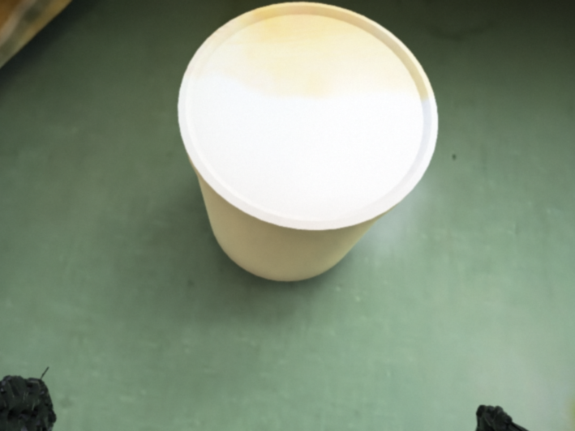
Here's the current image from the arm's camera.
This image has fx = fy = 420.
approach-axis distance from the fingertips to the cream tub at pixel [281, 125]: 2.7 inches.
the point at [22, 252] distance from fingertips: 6.9 inches.
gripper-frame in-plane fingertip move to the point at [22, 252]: 5.0 inches to the left / 0.6 inches down.
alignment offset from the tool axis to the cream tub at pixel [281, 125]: 0.2 inches to the right / 2.1 inches up.
